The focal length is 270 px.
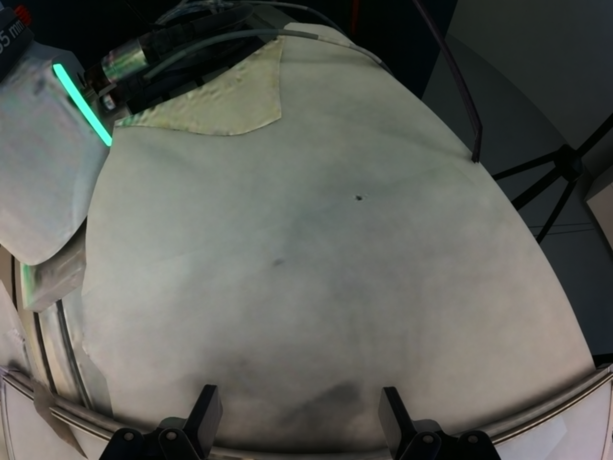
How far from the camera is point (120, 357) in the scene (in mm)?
137

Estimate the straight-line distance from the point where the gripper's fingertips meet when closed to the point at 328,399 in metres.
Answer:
0.019

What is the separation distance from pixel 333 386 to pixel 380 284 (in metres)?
0.069

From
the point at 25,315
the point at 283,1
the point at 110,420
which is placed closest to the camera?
the point at 110,420

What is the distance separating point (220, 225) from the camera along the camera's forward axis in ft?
0.554

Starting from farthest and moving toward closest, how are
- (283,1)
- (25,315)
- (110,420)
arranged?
(283,1)
(25,315)
(110,420)

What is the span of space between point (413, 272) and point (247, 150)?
0.144 metres

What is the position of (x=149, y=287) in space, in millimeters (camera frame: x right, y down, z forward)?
(-101, 37, 150)

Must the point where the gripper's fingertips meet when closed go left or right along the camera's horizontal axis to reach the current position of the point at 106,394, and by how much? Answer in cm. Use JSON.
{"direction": "left", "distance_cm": 14.0}

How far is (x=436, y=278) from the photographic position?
0.162m

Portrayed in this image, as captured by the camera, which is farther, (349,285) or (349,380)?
(349,285)

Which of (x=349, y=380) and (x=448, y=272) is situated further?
(x=448, y=272)

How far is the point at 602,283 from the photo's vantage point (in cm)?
85.2

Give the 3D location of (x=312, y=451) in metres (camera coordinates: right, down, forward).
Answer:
(0.003, 0.131, 0.122)

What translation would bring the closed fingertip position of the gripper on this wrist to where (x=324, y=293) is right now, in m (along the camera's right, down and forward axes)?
(0.014, -0.050, 0.027)

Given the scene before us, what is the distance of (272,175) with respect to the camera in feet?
0.617

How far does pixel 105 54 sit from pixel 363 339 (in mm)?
533

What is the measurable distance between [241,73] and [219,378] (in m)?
0.237

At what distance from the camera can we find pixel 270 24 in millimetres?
296

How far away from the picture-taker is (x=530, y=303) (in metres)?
0.152

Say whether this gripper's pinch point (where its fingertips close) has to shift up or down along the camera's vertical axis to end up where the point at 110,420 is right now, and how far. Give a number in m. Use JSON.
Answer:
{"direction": "down", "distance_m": 0.042}

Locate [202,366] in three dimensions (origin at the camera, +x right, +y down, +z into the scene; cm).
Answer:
(-6.3, 8.3, 14.2)

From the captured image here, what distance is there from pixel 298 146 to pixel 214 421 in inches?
7.43

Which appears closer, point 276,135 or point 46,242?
point 46,242

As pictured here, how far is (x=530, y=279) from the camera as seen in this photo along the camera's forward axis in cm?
15.9

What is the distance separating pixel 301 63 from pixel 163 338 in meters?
0.269

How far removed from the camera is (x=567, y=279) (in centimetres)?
88.1
